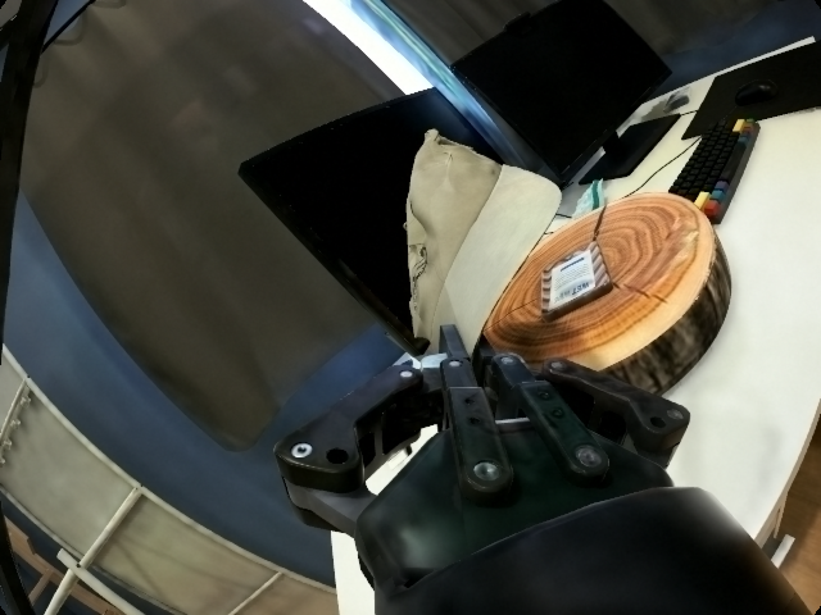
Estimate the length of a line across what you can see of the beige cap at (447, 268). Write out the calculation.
True size: about 13.8 cm
Edge pixels: (416, 338), (495, 162)
Size in pixels = sqrt((495 - 416)^2 + (338 - 162)^2) = 193 px
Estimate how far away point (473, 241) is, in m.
0.182
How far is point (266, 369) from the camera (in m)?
0.645
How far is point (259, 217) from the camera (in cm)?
64.5
